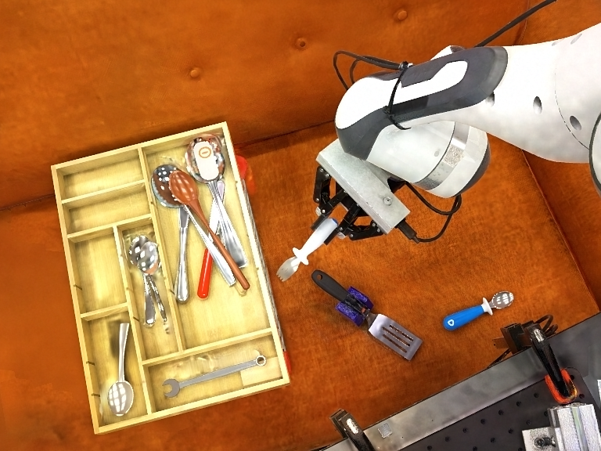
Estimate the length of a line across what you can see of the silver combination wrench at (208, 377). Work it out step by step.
Actual size: about 15.2 cm
Edges: (172, 387), (266, 362)
Apparent size = sqrt((266 - 172)^2 + (387 - 362)^2) = 97 px
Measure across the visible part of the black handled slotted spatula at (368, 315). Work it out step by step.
Actual size: about 22.3 cm
Edges: (311, 277), (417, 348)
Apparent size = sqrt((417 - 311)^2 + (348 - 277)^2) = 128 px
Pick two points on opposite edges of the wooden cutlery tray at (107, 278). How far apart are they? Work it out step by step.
Actual size: about 44.4 cm
Edges: (137, 144), (194, 410)
Apparent size = sqrt((194 - 137)^2 + (410 - 144)^2) = 272 px
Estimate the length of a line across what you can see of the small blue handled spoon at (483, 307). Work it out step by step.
Actual size: about 13.4 cm
Edges: (442, 323), (513, 296)
Apparent size = sqrt((513 - 442)^2 + (323 - 296)^2) = 76 px
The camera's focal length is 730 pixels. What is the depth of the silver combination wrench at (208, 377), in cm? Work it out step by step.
Distance from the camera = focal length * actual size / apparent size = 730 * 15.2 / 97 = 114.4 cm
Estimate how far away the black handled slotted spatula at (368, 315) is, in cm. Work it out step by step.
Distance from the camera = focal length * actual size / apparent size = 730 * 22.3 / 128 = 127.2 cm
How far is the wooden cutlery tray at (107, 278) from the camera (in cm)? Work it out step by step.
Distance from the camera = focal length * actual size / apparent size = 730 * 44.4 / 272 = 119.2 cm
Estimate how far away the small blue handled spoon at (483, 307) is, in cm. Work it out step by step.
Distance from the camera = focal length * actual size / apparent size = 730 * 13.4 / 76 = 128.7 cm
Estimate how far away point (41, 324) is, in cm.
129.6
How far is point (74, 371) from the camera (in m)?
1.270
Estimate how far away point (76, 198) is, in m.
1.200
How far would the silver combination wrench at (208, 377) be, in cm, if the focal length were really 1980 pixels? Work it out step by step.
Distance from the camera = focal length * actual size / apparent size = 1980 * 15.2 / 97 = 310.3 cm
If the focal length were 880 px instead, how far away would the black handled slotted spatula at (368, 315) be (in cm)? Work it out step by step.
Distance from the camera = focal length * actual size / apparent size = 880 * 22.3 / 128 = 153.3 cm
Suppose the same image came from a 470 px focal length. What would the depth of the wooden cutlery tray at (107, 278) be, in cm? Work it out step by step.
Distance from the camera = focal length * actual size / apparent size = 470 * 44.4 / 272 = 76.7 cm
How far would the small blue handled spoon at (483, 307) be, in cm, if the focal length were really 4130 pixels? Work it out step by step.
Distance from the camera = focal length * actual size / apparent size = 4130 * 13.4 / 76 = 728.2 cm
